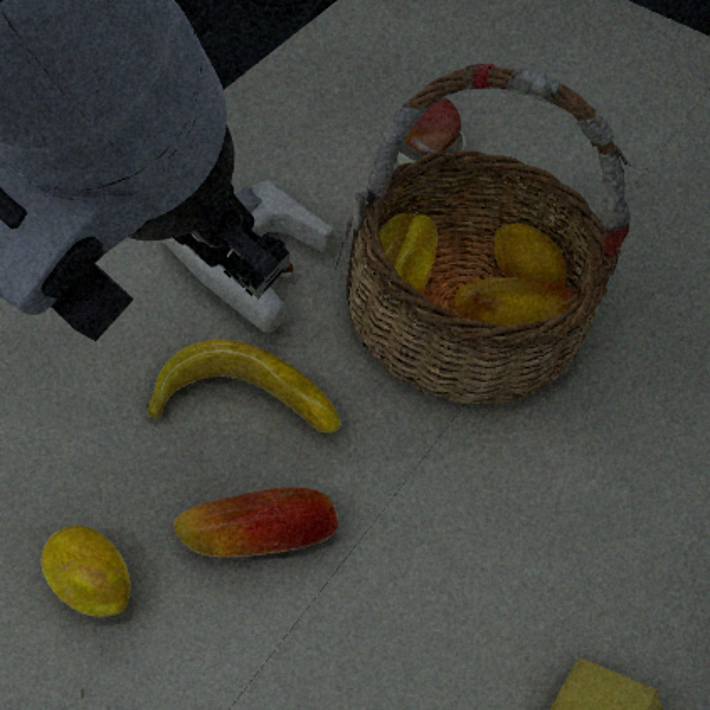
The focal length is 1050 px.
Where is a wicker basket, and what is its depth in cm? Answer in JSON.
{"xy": [463, 365], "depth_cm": 82.8}
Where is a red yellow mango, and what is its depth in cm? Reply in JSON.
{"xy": [222, 537], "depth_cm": 74.2}
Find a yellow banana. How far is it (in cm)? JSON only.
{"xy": [266, 372], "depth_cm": 84.2}
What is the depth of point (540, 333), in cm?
79.6
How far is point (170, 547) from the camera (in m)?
0.78
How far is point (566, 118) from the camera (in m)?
1.10
